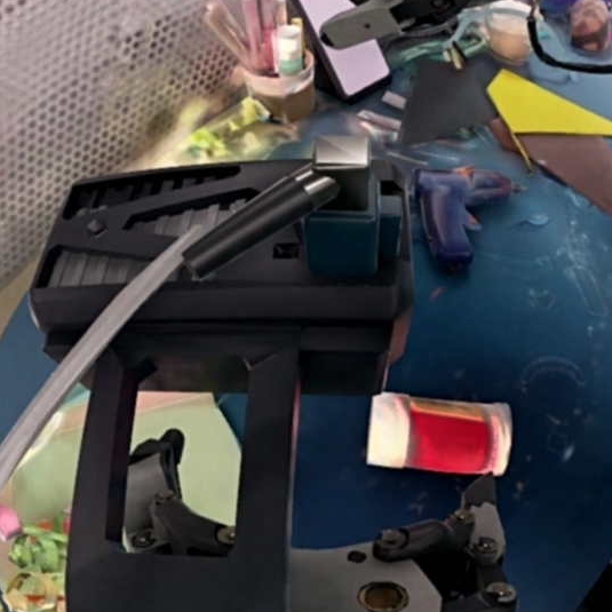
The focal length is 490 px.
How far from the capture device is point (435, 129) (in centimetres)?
50.4

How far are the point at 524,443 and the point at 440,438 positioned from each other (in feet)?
0.291

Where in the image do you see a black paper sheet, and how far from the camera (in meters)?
[444,104], 0.528 meters

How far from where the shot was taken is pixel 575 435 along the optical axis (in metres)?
0.330

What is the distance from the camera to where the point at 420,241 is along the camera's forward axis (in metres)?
0.428

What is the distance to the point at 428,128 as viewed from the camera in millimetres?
505

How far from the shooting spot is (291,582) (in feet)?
0.370

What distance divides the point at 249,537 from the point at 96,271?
51mm

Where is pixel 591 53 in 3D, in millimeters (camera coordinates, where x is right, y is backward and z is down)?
(424, -616, -421)

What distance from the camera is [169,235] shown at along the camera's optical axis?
0.083 m

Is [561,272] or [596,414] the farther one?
[561,272]

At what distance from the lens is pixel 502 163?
1.571 feet

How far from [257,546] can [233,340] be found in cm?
3.1

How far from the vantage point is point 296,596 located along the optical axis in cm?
10.7

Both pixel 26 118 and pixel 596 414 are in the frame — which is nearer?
pixel 596 414

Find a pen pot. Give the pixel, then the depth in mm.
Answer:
[273, 102], 499 mm

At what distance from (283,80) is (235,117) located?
0.086 metres

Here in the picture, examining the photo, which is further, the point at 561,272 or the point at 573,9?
the point at 573,9

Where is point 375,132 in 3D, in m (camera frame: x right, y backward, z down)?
(0.071, -0.508, -0.190)

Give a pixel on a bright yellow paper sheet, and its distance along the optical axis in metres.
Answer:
(537, 104), 0.528 metres
